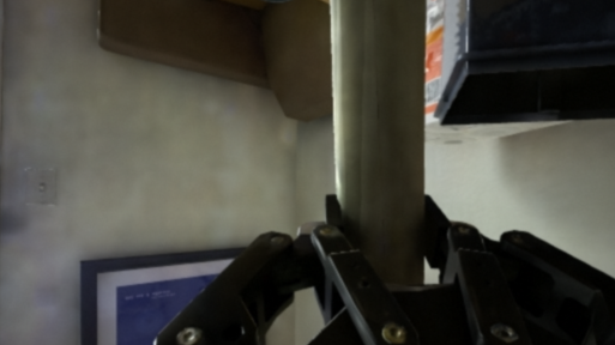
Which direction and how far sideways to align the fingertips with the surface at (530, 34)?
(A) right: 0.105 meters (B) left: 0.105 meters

(A)

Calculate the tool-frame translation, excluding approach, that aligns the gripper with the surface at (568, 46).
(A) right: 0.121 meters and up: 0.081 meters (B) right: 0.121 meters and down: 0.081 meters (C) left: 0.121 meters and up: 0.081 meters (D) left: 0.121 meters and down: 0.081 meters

(A)

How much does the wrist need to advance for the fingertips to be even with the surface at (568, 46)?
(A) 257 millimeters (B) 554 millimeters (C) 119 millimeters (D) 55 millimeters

(D)

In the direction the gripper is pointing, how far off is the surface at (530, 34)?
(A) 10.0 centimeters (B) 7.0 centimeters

(B)

